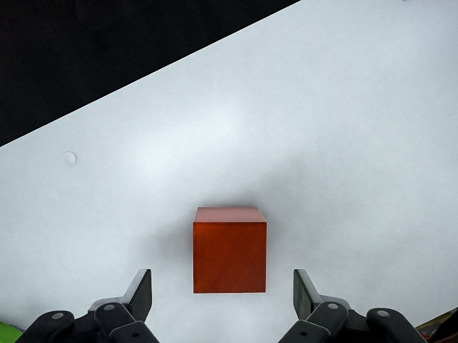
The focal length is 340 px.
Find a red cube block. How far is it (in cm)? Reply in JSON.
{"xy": [232, 262], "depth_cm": 23.2}
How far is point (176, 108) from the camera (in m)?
0.272
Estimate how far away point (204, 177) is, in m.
0.278
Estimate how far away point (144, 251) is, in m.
0.281
